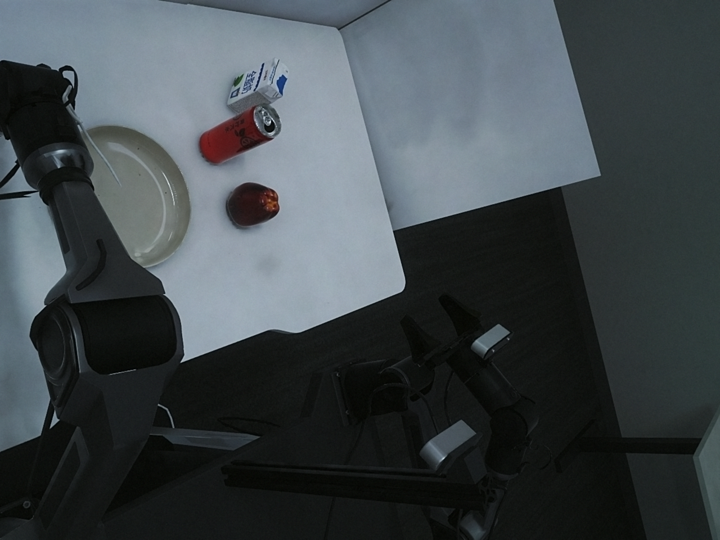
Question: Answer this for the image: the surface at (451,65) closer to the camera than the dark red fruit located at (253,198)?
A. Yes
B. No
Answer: B

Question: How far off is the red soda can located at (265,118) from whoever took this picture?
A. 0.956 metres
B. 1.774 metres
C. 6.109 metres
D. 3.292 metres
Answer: A

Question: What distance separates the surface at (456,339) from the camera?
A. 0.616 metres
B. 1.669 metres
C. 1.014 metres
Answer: C

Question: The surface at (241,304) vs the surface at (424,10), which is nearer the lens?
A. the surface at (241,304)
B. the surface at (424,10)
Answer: A

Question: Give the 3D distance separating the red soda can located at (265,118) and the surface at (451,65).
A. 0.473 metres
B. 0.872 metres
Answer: A

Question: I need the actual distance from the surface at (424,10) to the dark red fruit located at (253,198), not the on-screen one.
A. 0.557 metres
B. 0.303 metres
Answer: A

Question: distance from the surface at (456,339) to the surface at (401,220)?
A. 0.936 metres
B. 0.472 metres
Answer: B

